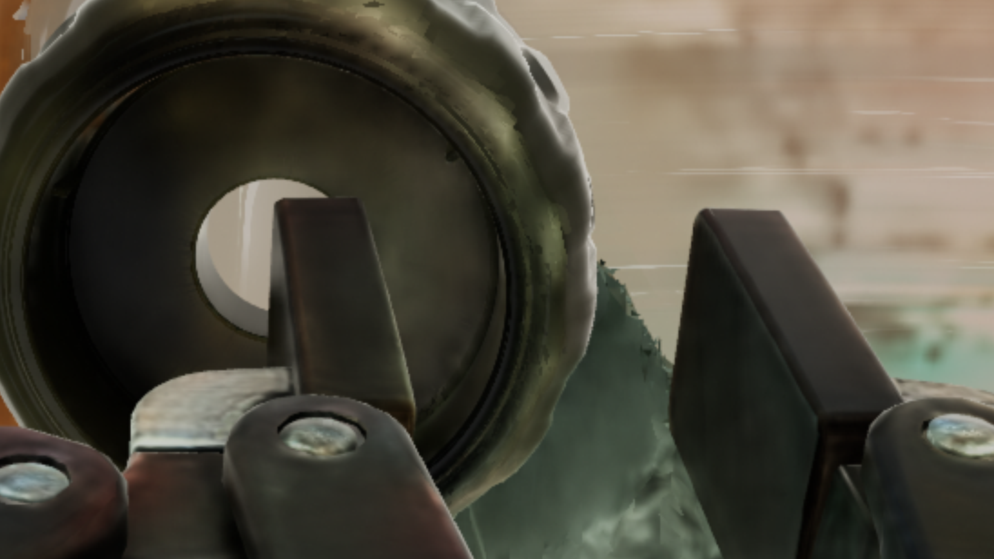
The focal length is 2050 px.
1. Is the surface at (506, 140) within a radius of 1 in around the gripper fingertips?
Yes
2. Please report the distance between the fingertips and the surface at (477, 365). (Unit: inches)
Approximately 0.6 in
